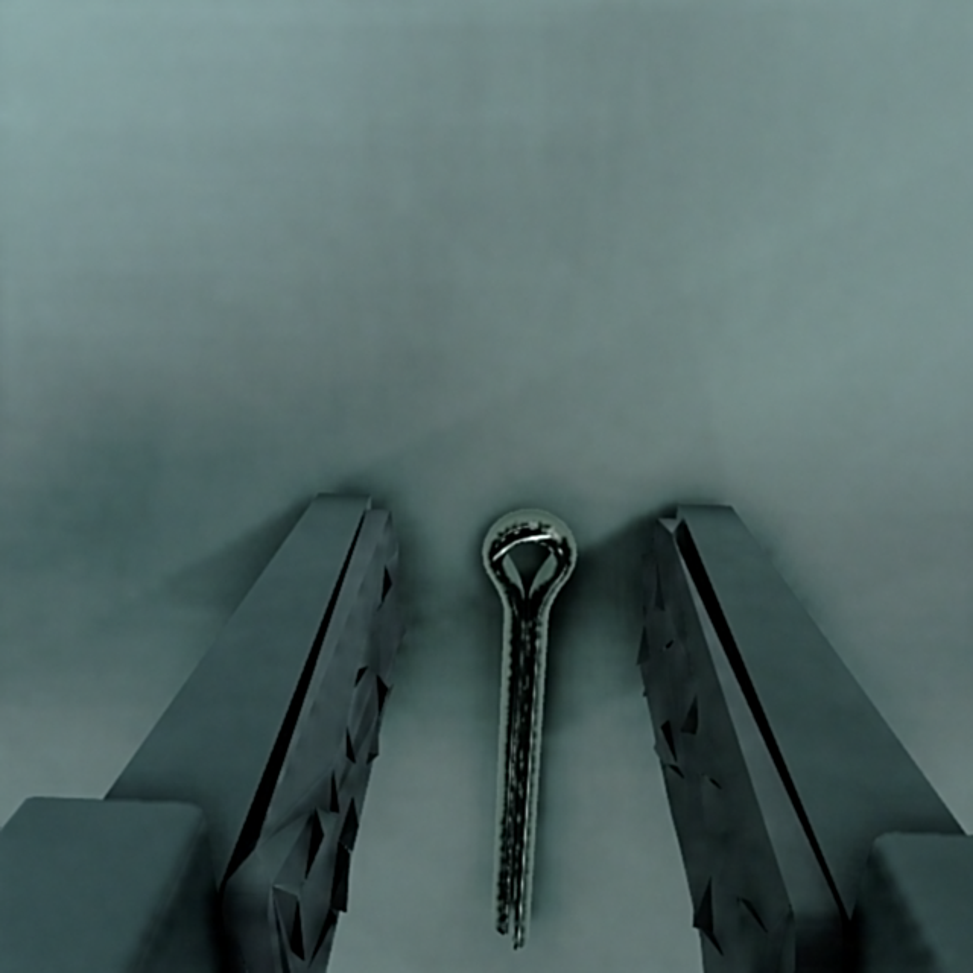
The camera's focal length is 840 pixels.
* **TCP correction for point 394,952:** 1.4 centimeters left and 5.3 centimeters down.
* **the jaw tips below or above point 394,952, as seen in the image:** Above.
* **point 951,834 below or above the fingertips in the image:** Below.
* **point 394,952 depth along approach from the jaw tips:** 0.5 centimeters.
